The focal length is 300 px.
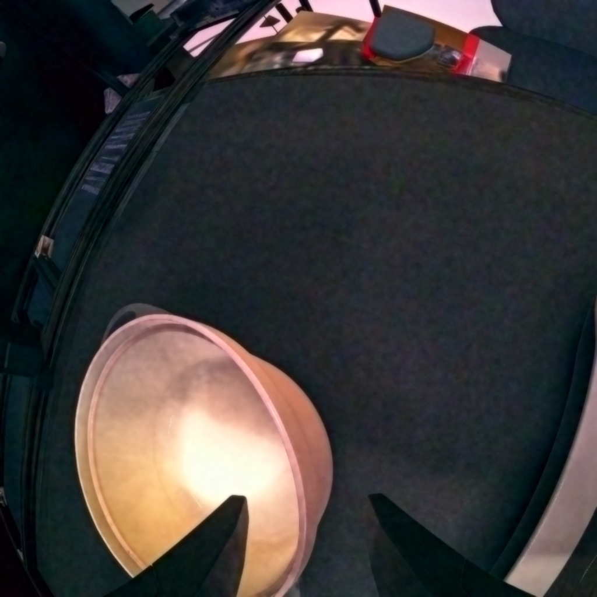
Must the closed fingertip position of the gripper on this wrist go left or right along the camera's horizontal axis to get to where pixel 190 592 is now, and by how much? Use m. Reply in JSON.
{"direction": "left", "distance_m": 0.020}

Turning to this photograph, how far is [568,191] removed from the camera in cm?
10.0

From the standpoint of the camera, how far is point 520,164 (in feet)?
0.374

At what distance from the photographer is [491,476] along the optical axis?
8.9 cm

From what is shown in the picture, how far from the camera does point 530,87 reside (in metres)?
0.321

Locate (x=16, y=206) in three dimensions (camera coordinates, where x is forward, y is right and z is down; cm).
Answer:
(30.4, -43.3, -14.1)

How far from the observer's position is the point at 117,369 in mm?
119

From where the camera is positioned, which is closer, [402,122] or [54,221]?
[402,122]

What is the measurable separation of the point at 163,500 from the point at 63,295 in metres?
0.215

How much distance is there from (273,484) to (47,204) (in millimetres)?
507

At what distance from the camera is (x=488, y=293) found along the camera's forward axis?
0.360 feet

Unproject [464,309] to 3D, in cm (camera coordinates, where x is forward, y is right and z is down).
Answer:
(11.2, 6.9, 0.5)

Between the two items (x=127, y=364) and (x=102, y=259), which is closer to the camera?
(x=127, y=364)

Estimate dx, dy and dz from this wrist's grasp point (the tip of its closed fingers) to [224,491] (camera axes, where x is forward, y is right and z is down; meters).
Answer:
(0.060, -0.040, 0.040)

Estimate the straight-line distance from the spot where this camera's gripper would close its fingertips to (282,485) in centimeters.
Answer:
5.8

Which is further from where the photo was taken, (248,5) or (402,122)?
(248,5)

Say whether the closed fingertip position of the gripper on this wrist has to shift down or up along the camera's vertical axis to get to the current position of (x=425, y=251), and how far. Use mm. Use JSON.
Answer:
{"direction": "up", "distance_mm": 79}

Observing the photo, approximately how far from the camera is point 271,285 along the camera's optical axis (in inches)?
6.00

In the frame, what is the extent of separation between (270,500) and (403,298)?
0.363 ft

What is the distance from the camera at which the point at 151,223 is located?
0.697ft

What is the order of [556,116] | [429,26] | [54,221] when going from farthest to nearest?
1. [429,26]
2. [54,221]
3. [556,116]

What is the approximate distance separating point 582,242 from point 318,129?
0.531 ft

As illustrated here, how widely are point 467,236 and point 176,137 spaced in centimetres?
25.5

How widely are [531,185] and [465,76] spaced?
0.095 m

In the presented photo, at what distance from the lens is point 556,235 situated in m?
0.100

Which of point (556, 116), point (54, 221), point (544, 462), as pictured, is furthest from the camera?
point (54, 221)

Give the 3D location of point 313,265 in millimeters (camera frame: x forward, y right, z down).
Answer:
(146, 7, -16)
